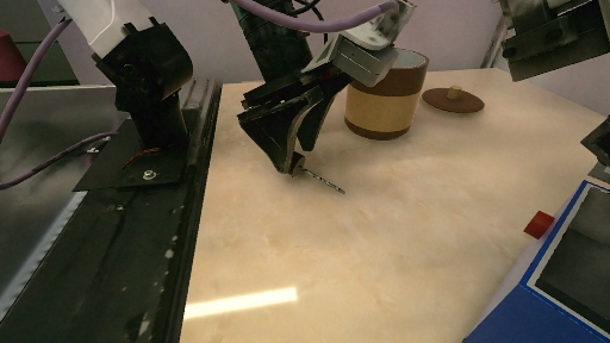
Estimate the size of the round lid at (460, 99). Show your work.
Physical size ≈ 11.1 cm
Endpoints: (423, 99), (481, 99)
Size in the image = 481 - 423 = 58 px
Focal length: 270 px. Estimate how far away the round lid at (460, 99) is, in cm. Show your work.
Distance from the camera = focal length × physical size / size in the image = 270 × 11.1 / 58 = 51.7 cm
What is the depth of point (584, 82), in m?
0.551
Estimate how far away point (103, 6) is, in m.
0.270
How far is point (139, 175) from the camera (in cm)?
33.3
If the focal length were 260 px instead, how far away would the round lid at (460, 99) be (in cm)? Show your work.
Distance from the camera = focal length × physical size / size in the image = 260 × 11.1 / 58 = 49.8 cm
